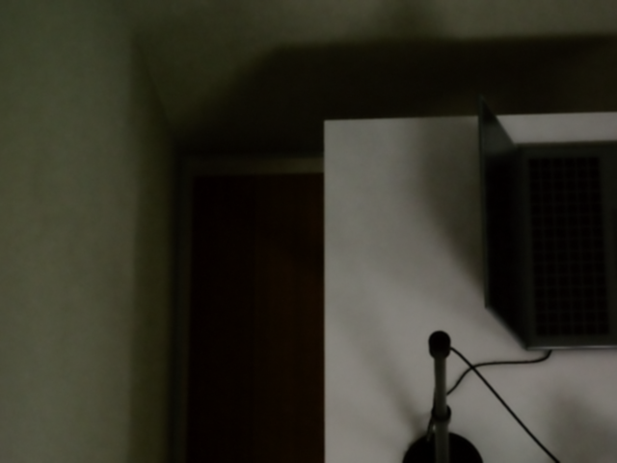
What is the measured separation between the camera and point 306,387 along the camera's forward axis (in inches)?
130.96

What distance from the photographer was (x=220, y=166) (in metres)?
3.442

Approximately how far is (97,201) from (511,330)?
0.632m

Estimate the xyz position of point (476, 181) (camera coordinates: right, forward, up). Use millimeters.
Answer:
(256, 2650, 76)

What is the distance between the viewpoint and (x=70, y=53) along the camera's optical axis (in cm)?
239.8

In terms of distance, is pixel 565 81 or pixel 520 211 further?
pixel 565 81

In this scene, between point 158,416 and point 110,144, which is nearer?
point 110,144

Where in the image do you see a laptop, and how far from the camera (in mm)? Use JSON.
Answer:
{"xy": [567, 276], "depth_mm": 2574}

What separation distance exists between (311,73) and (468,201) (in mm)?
538

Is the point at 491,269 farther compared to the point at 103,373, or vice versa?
the point at 103,373

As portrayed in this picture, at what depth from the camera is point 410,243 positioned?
2625 mm

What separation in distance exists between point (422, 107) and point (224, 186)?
19.28 inches

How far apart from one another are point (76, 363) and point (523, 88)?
1106 mm

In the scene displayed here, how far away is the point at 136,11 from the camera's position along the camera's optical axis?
2841 millimetres

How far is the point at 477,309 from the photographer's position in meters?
2.582

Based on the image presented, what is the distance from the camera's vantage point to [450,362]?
255.8 centimetres

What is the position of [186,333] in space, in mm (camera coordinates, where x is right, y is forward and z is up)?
(-234, 3345, -195)

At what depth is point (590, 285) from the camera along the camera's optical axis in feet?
8.422
